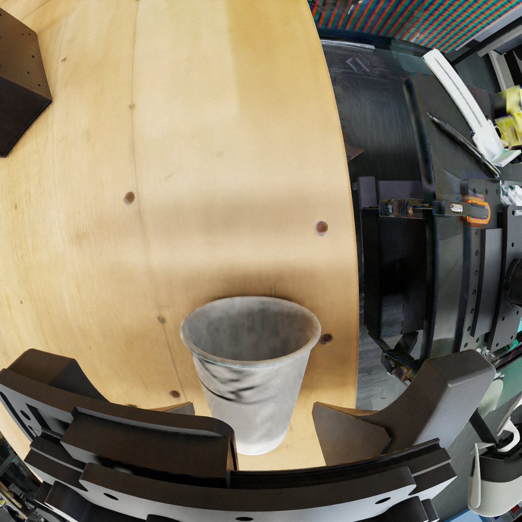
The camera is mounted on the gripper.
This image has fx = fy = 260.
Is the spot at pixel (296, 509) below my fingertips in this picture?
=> Yes.
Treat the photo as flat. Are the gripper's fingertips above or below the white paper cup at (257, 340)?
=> Below.
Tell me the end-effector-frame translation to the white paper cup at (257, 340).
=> 0.3 cm right / 2.5 cm up / 4.2 cm forward.
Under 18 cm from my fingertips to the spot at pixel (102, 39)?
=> No.
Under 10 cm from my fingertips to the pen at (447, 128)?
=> No.
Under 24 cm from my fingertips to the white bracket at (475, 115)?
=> No.
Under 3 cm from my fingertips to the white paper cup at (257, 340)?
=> No.
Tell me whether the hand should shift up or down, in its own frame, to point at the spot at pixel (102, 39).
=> Up.
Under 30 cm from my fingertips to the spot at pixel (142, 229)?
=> Yes.
